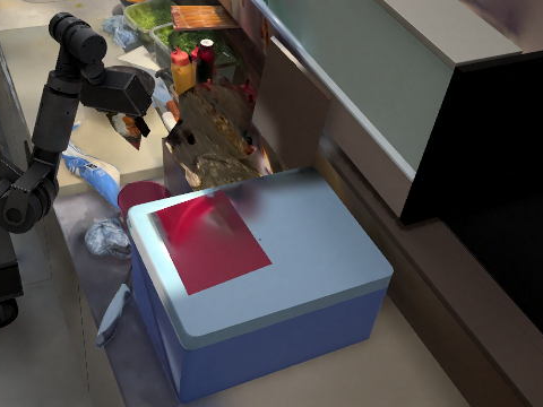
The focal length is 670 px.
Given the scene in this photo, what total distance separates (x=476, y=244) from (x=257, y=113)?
0.60 metres

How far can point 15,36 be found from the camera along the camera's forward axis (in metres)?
1.98

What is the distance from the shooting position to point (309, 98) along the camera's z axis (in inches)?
55.47

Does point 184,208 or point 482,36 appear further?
point 184,208

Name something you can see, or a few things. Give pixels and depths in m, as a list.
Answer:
- blue box (205, 267): 1.203 m
- blue cleaning cloth (121, 33): 2.024 m

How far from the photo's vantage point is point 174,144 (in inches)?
60.67

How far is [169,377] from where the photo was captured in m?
1.26

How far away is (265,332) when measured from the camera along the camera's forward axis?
3.886 ft

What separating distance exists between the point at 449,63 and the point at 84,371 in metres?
1.47

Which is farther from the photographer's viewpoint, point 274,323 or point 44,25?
point 44,25

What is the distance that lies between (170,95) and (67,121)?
0.64m

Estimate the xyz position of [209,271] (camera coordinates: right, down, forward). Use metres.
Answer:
(-0.110, 0.122, 1.197)

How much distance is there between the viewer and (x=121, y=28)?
6.698 ft

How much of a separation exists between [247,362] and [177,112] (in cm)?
82.4

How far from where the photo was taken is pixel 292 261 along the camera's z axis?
4.072ft

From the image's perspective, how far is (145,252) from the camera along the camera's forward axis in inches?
48.03

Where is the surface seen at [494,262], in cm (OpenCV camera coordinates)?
(40.5, 10.8, 124.3)

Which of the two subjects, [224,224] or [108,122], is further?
[108,122]
